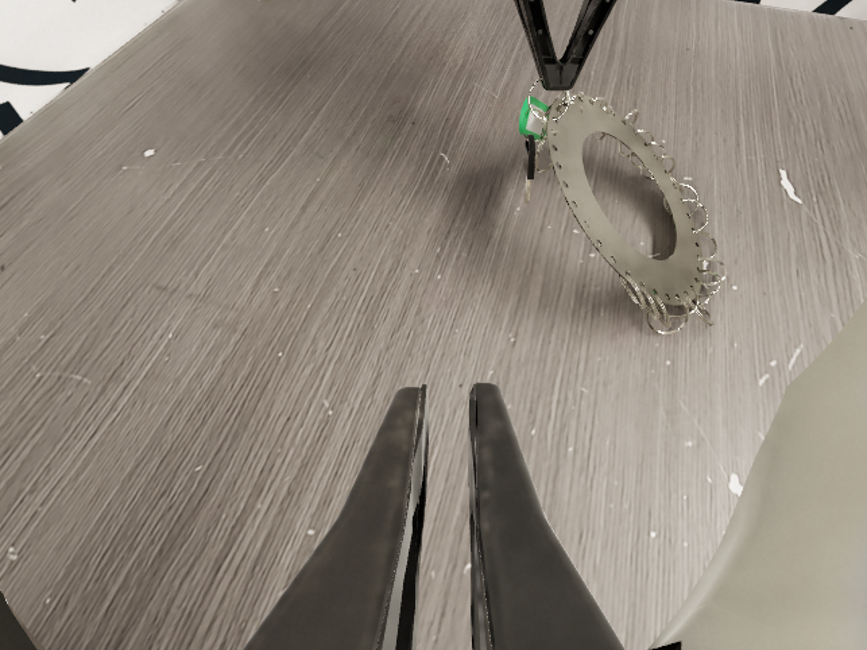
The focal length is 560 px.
the keyring near [571, 132] left-right offset from the gripper axis: right 0.062 m
the surface at [352, 294] side relative to gripper (left/right): left
lateral correction for the surface at [185, 421]: left
gripper advance needed to reach the keyring near [571, 132]: 0.218 m
